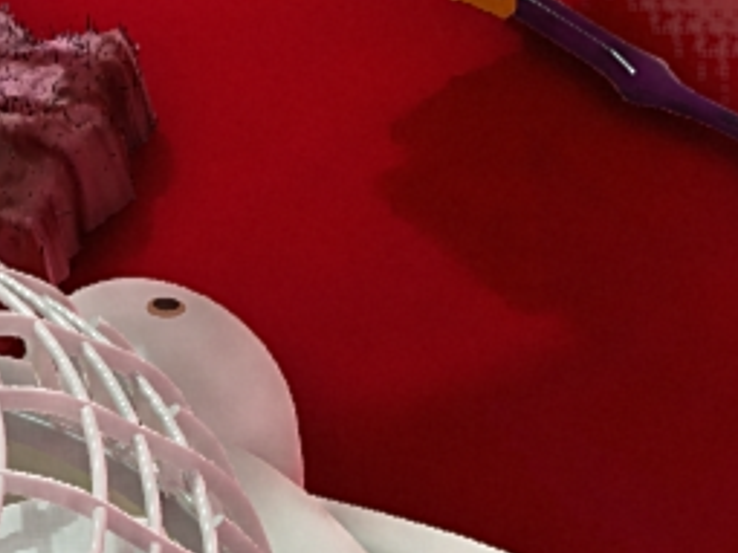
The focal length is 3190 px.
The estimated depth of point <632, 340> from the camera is 670 millimeters.
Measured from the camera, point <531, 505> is 642 millimeters away.
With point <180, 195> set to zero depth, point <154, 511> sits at -218 millimeters.
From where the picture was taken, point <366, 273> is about 688 millimeters away.
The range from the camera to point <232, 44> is 740 millimeters.
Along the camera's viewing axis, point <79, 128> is 691 millimeters out.
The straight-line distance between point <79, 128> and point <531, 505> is 132 millimeters.
